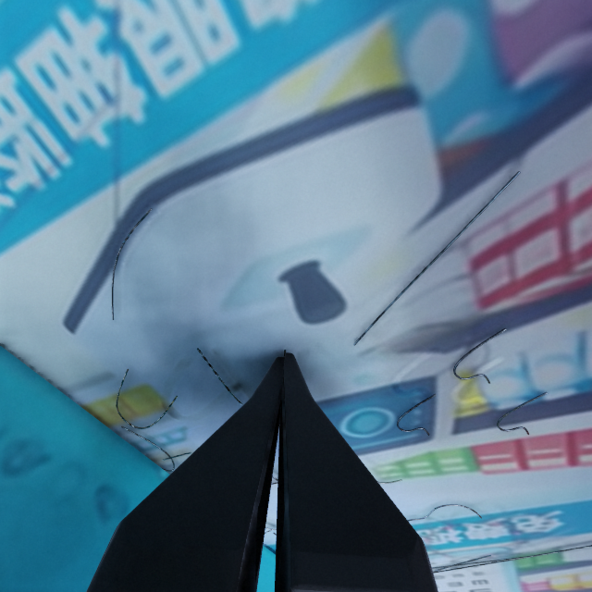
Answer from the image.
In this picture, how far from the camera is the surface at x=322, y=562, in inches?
1.5
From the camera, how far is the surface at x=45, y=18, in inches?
2.6
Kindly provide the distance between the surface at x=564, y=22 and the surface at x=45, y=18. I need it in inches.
4.5
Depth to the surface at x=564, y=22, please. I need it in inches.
2.4
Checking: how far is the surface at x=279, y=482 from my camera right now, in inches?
3.4
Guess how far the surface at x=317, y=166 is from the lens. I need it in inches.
3.1
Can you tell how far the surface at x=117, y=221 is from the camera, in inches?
3.5
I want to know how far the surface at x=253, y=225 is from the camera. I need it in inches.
3.5
